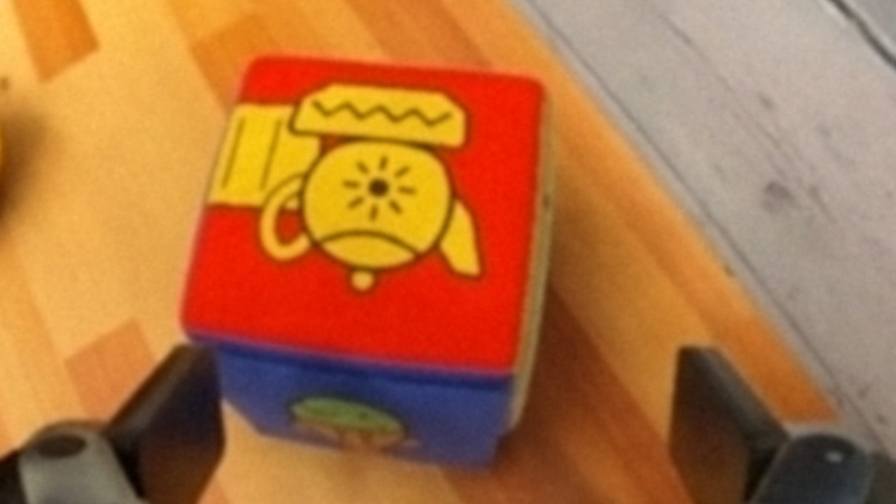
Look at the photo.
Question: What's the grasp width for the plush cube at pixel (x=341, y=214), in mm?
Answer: ~79 millimeters.

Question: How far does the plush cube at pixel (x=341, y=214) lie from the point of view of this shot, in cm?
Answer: ~17.0 centimeters.

